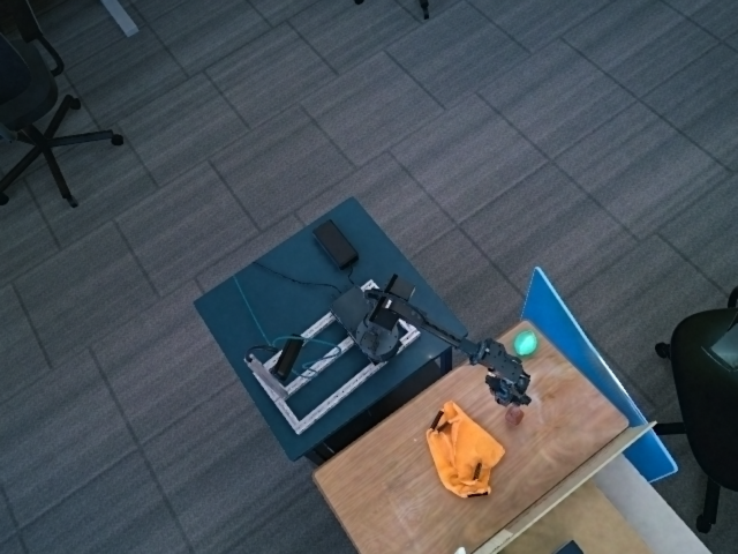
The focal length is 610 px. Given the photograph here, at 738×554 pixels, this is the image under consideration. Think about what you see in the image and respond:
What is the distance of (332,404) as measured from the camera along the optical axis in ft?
4.767

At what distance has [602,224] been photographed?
2.423 metres

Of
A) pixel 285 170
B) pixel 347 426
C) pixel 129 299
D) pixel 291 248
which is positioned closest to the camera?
pixel 291 248

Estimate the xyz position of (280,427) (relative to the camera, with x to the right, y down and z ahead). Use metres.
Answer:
(-0.212, 0.361, 1.464)

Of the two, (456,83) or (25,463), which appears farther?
(456,83)

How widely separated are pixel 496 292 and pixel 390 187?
654 mm

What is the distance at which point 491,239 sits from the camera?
2.455 meters

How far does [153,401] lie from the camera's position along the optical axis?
7.680ft

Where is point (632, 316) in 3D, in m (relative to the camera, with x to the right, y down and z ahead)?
(0.972, 0.147, 2.249)

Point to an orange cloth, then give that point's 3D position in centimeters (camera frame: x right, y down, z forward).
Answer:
[465,446], at (21.7, 38.1, 137.6)

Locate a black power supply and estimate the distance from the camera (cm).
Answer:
(338, 255), 160.4 cm

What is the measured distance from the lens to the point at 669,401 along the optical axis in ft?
6.914

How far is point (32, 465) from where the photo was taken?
7.518 ft

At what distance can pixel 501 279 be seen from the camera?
2376 millimetres

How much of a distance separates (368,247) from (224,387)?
1.013 m

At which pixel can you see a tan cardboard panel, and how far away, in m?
[520, 521], 1.256 m

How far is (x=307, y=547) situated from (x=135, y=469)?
2.316 ft

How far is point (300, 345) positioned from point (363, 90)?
1.985m

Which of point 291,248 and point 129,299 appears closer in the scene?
point 291,248

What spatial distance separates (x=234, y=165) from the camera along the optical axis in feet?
9.104
